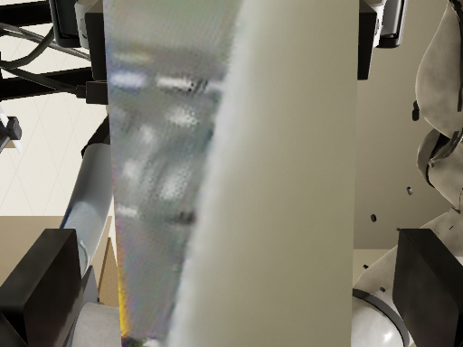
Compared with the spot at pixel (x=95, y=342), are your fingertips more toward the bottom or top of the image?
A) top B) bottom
A)
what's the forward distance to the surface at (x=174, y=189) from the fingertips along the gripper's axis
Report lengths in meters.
0.015 m.
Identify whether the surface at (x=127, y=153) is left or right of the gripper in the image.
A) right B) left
B)
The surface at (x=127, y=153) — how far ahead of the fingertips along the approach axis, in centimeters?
1.7 cm.
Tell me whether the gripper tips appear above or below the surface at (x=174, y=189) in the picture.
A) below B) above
A)
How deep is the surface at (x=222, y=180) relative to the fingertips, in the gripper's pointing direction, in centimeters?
1.6 cm.
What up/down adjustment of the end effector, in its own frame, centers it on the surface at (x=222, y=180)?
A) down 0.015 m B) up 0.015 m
B)
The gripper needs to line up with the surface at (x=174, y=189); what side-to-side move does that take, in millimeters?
Left 20 mm.
